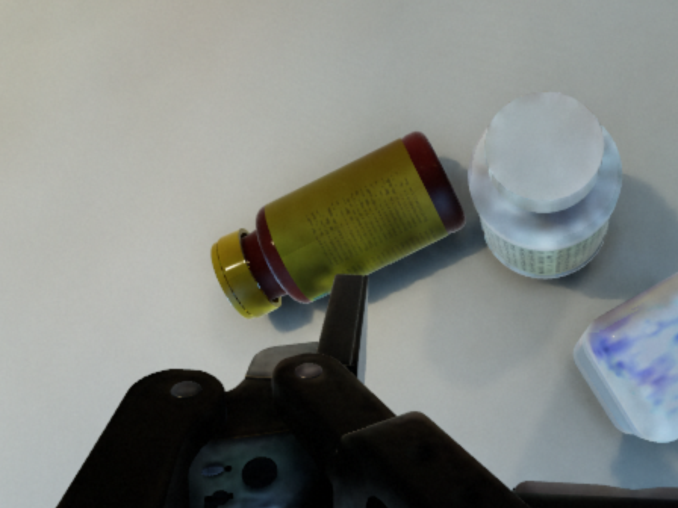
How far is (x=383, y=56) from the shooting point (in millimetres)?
375

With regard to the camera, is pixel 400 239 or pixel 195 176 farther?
pixel 195 176

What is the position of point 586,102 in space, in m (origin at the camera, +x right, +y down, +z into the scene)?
(0.118, -0.072, 0.343)

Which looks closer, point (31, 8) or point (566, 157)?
point (566, 157)

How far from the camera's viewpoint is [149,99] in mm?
406

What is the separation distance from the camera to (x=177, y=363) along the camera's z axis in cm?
36.8

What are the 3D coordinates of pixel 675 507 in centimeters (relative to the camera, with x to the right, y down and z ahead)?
(4.2, 3.2, 9.3)

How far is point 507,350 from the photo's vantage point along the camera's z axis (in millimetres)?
328

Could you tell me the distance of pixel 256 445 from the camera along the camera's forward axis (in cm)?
11.3

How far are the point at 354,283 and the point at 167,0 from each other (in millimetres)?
319

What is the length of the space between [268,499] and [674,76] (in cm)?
29.9

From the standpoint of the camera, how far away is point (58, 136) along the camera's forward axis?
41.5cm

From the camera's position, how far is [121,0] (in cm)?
42.6

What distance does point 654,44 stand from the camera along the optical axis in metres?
0.340

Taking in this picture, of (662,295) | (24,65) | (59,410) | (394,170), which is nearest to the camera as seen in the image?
(662,295)

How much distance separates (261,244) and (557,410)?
0.145 meters

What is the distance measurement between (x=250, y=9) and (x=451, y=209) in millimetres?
176

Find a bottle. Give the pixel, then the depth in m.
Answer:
(315, 227), 0.312 m
